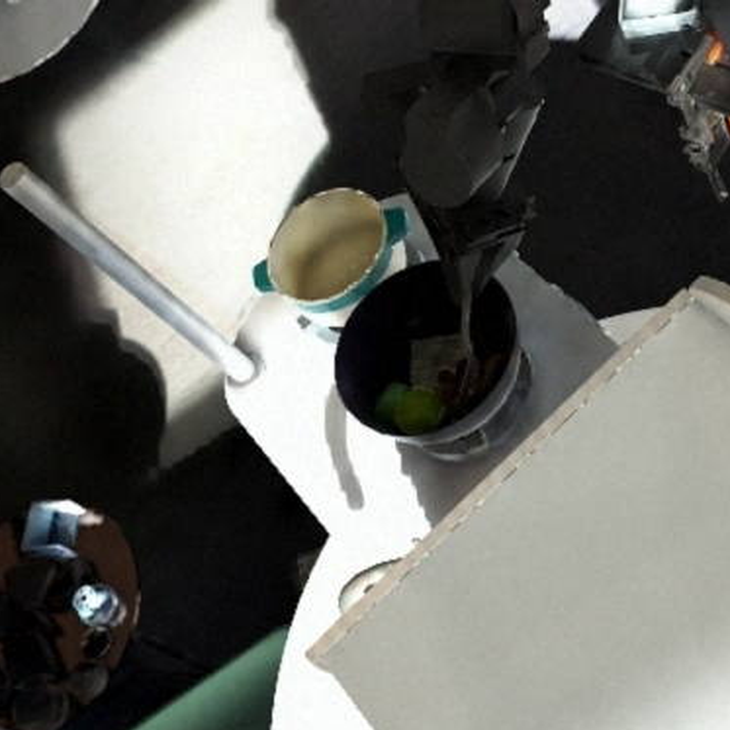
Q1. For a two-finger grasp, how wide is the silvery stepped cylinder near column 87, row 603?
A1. approx. 0.2 feet

